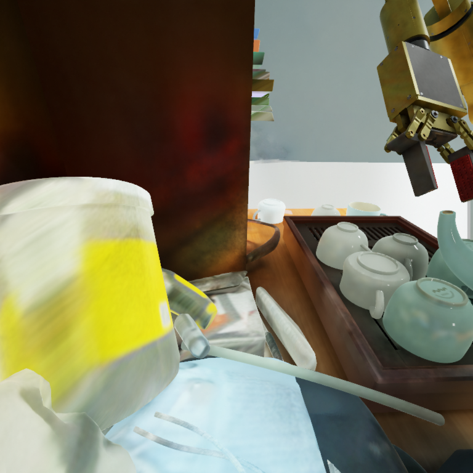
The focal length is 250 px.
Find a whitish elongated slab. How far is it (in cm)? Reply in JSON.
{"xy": [281, 324], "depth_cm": 25.8}
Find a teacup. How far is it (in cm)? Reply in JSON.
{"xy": [428, 309], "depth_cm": 19.7}
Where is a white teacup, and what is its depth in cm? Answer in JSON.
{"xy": [359, 270], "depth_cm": 25.1}
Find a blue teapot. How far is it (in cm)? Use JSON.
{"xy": [457, 258], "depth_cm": 23.5}
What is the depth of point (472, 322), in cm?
19.0
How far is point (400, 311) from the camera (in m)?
0.212
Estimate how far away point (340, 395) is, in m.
0.173
